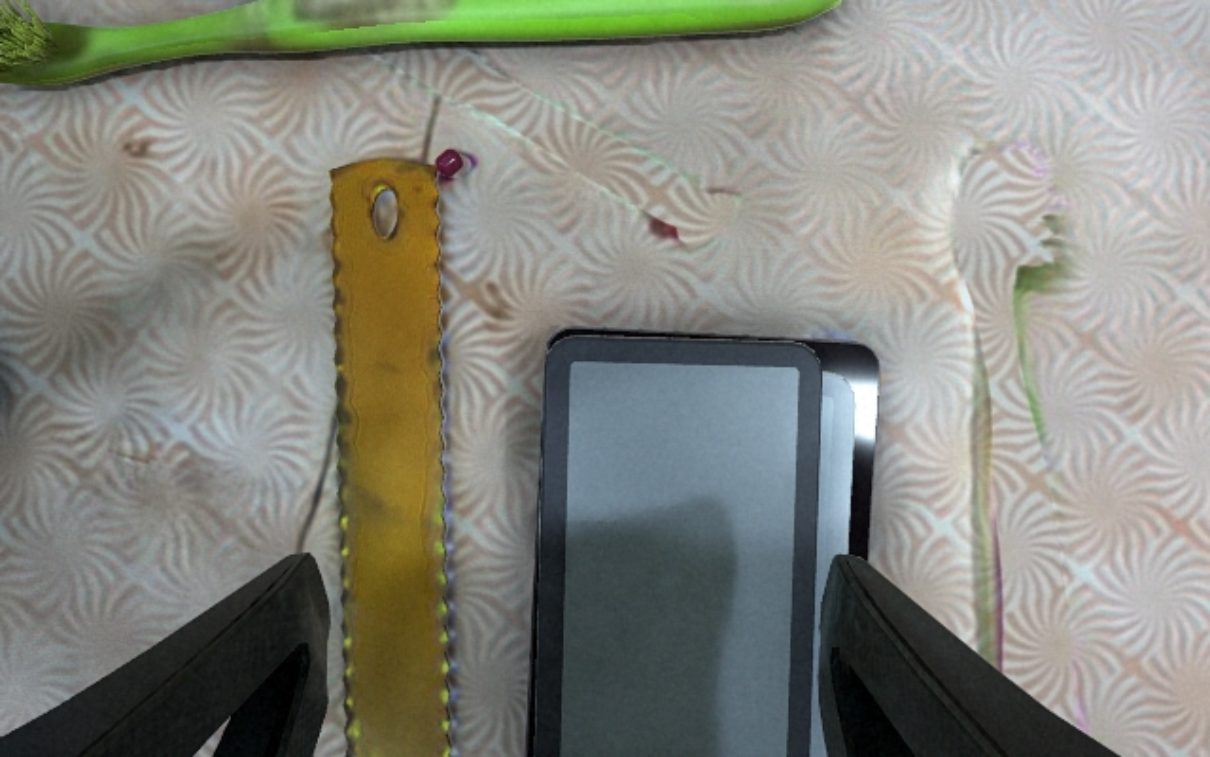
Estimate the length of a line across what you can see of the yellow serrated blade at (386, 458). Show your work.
Real size ≈ 2.3 cm
Edge pixels: (338, 460), (441, 457)
Size in pixels = √((441 − 338)² + (460 − 457)²) = 103 px
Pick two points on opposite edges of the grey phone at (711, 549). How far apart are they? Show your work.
Real size ≈ 5.3 cm
Edge pixels: (539, 545), (816, 552)
Size in pixels = √((816 − 539)² + (552 − 545)²) = 277 px
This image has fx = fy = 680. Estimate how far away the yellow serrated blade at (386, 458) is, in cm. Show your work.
Depth = focal length × real size ÷ size in pixels = 680 × 2.3 ÷ 103 = 15.2 cm
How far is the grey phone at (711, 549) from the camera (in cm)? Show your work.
Depth = focal length × real size ÷ size in pixels = 680 × 5.3 ÷ 277 = 13.0 cm
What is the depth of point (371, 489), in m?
0.151
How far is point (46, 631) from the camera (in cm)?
15.3
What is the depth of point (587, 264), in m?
0.153
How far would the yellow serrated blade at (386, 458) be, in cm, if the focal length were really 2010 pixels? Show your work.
Depth = focal length × real size ÷ size in pixels = 2010 × 2.3 ÷ 103 = 44.9 cm
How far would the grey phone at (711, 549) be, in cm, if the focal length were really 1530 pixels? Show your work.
Depth = focal length × real size ÷ size in pixels = 1530 × 5.3 ÷ 277 = 29.3 cm
